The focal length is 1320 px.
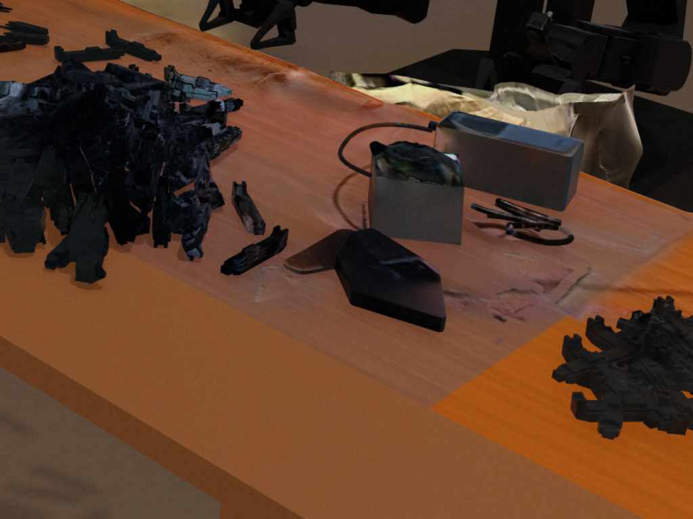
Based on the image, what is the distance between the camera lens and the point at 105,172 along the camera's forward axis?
108.9 cm

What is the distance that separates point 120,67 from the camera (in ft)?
4.244

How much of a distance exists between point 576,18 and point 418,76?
391 millimetres

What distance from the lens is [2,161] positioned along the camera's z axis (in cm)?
108.7

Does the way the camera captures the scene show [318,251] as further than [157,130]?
No

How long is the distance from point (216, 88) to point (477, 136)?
30.9 cm

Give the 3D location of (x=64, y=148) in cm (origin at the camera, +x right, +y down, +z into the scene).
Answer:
(-24.3, -9.6, 113.6)

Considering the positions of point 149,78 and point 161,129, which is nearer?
point 161,129

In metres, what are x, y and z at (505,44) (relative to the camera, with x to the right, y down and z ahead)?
(0.279, -0.376, 2.304)

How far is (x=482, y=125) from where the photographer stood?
1215mm

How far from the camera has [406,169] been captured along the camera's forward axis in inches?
42.69

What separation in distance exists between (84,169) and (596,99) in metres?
0.660

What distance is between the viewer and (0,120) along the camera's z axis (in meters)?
1.164

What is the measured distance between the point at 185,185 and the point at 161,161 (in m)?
0.047

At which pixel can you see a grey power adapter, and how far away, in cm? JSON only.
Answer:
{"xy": [498, 171], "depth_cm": 119.7}

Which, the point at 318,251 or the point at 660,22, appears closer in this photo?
the point at 318,251

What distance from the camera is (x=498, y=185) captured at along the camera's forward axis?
120.4 centimetres

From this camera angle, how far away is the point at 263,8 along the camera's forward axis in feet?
6.678
